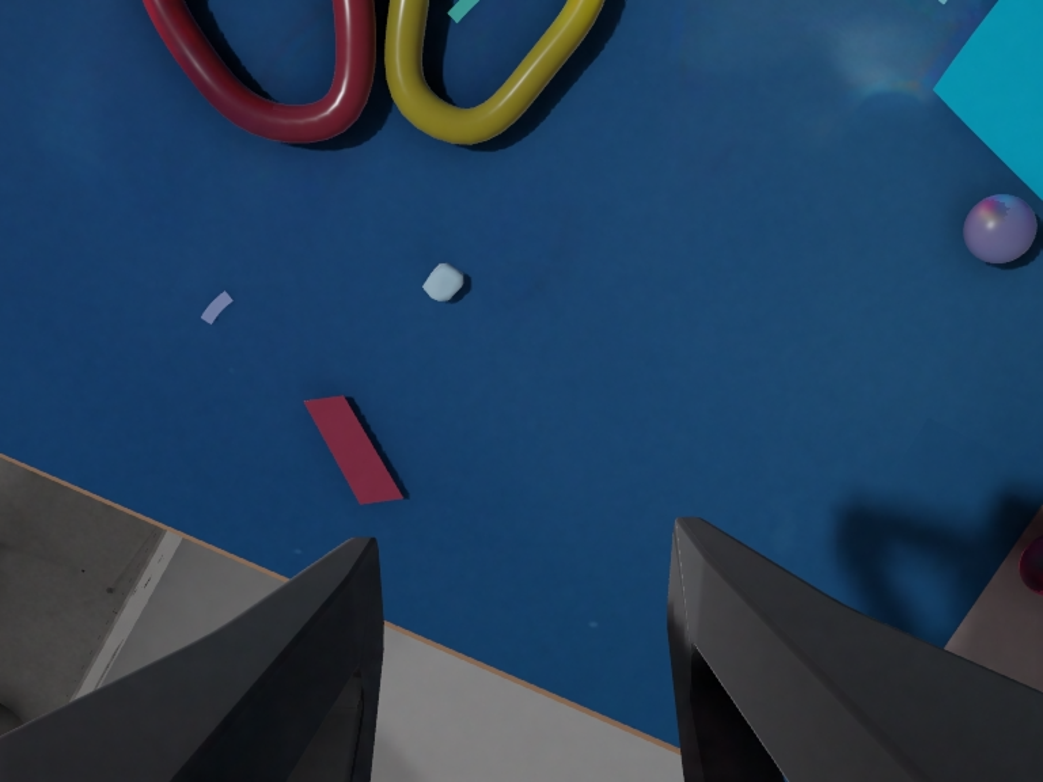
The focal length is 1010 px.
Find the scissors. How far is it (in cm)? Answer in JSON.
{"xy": [277, 118], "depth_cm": 22.4}
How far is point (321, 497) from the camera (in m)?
0.259
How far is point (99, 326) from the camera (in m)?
0.246
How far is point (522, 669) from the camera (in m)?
0.274
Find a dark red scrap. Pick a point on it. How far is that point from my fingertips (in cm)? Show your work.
Where the fingertips would meet: at (524, 579), depth ≈ 11.0 cm
Dark red scrap: at (380, 486), depth ≈ 25.5 cm
Forward = object depth - fingertip depth = 25.5 - 11.0 = 14.5 cm
Right of the fingertips ≈ -3.6 cm
Down from the fingertips ≈ 0.4 cm
Total distance = √(forward² + right² + down²) = √(14.5² + (-3.6)² + 0.4²) = 14.9 cm
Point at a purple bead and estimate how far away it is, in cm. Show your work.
Location: (1004, 228)
Edges: (976, 205), (1023, 252)
Size in pixels = √((1023 - 976)² + (252 - 205)²) = 66 px
Actual size ≈ 1.5 cm
Depth = focal length × actual size / size in pixels = 1010 × 1.5 / 66 = 23.0 cm
